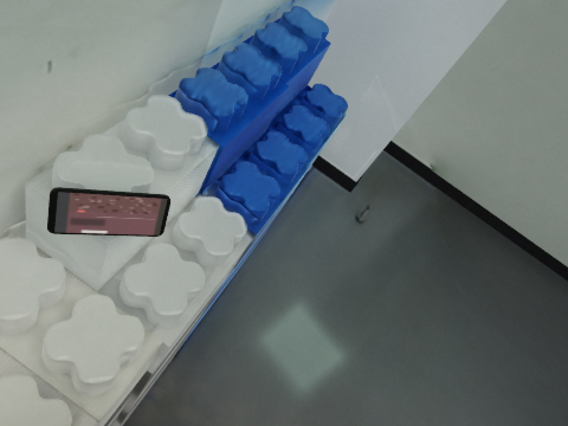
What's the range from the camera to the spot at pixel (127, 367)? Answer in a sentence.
The spot at pixel (127, 367) appears at a camera distance of 27.6 inches.
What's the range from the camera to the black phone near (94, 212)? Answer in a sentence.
The black phone near (94, 212) appears at a camera distance of 24.2 inches.
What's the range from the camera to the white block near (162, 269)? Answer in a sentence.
The white block near (162, 269) appears at a camera distance of 30.4 inches.
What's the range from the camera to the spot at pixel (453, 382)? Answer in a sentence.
The spot at pixel (453, 382) appears at a camera distance of 75.5 inches.
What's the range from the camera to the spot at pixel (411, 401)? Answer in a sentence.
The spot at pixel (411, 401) appears at a camera distance of 70.0 inches.
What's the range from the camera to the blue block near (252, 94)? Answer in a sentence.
The blue block near (252, 94) appears at a camera distance of 37.9 inches.
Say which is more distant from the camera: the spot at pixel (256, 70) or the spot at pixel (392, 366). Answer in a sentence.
Seen from the camera, of the spot at pixel (256, 70) and the spot at pixel (392, 366) the further one is the spot at pixel (392, 366).
